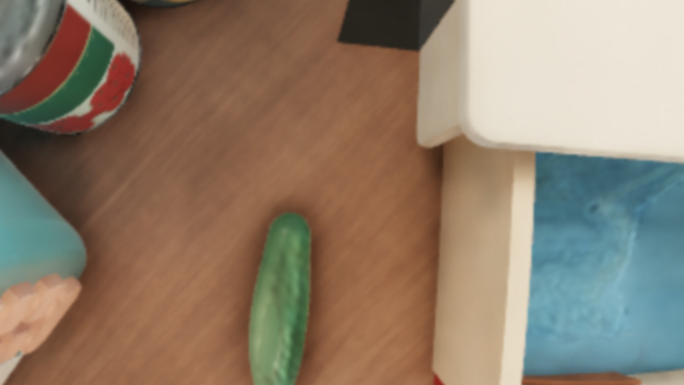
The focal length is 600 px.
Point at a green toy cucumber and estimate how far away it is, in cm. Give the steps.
Pixel: (283, 351)
Opposite edges: (253, 300), (308, 307)
Size in the image = √((308 - 253)² + (307 - 300)²) = 55 px
Real size ≈ 2.1 cm
Depth = focal length · real size / size in the image = 600 · 2.1 / 55 = 22.9 cm
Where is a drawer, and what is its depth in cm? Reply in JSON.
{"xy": [486, 277], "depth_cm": 17.2}
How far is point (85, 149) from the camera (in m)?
0.228
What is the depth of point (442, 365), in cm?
21.7
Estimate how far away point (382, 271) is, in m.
0.235
